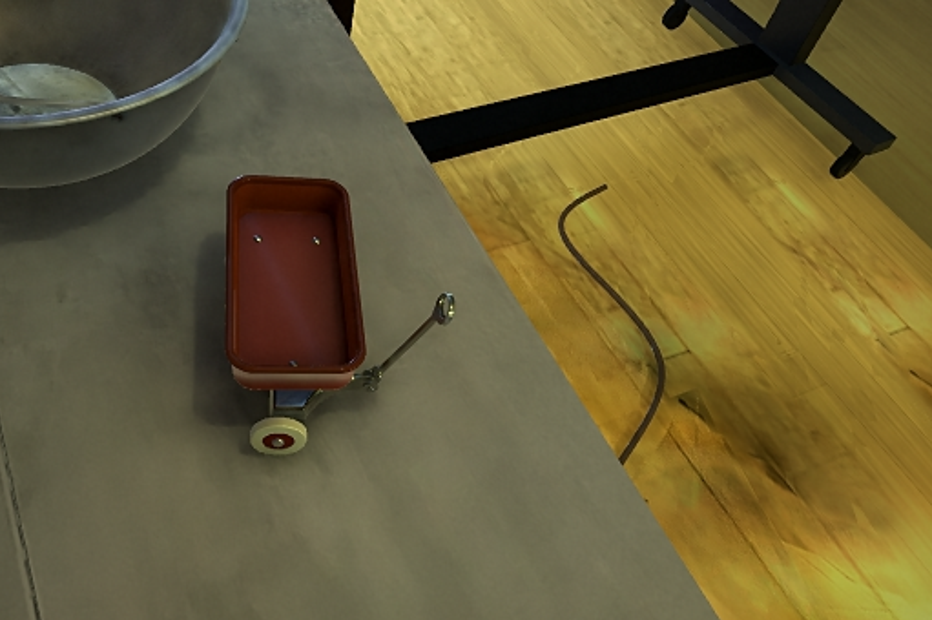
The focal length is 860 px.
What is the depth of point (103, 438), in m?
0.32
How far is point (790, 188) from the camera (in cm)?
177.9
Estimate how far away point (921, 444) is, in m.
1.41
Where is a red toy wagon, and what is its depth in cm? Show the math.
Location: (279, 259)
Edge pixels: (226, 235), (371, 391)
Apparent size = sqrt((371 - 226)^2 + (391 - 235)^2) = 213 px
True size ≈ 8.3 cm
Distance from the camera = focal length * true size / apparent size = 860 * 8.3 / 213 = 33.5 cm
